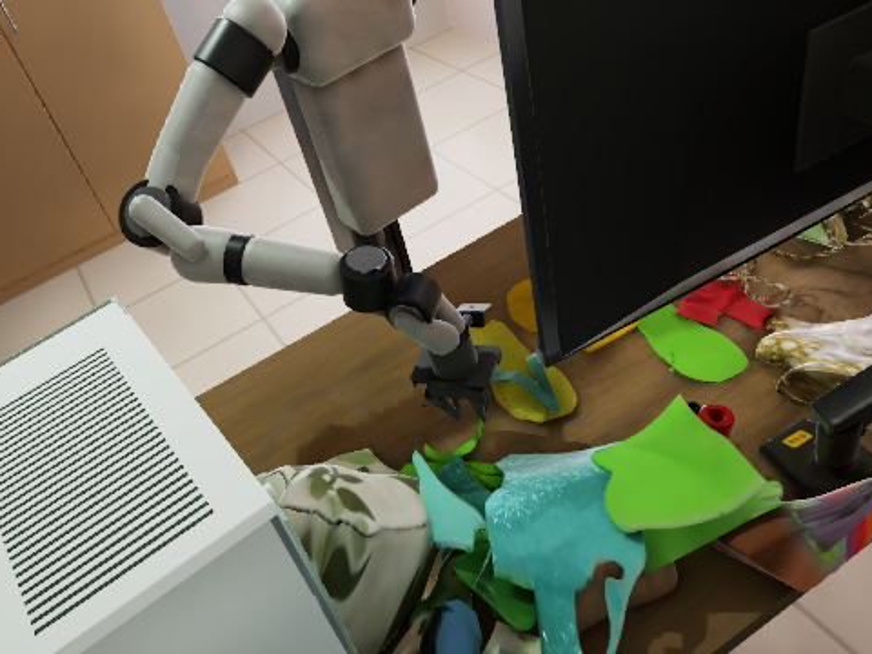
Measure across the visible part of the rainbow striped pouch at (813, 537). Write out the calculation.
Physical size: about 8.3 cm
Opposite edges: (793, 501), (833, 573)
Apparent size = sqrt((833 - 793)^2 + (573 - 501)^2) = 82 px
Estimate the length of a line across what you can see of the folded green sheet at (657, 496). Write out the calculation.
Physical size: about 14.6 cm
Opposite edges: (614, 524), (734, 447)
Apparent size = sqrt((734 - 614)^2 + (524 - 447)^2) = 143 px
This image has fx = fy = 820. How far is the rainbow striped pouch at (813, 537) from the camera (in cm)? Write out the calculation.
Distance = focal length * physical size / apparent size = 820 * 8.3 / 82 = 83.0 cm
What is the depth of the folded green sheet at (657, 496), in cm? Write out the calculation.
Distance = focal length * physical size / apparent size = 820 * 14.6 / 143 = 83.7 cm
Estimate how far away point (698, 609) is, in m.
0.83
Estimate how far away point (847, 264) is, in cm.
113.9
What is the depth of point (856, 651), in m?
1.46
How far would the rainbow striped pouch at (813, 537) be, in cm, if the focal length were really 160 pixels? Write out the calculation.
Distance = focal length * physical size / apparent size = 160 * 8.3 / 82 = 16.2 cm
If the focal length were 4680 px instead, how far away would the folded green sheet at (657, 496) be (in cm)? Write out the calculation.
Distance = focal length * physical size / apparent size = 4680 * 14.6 / 143 = 477.8 cm
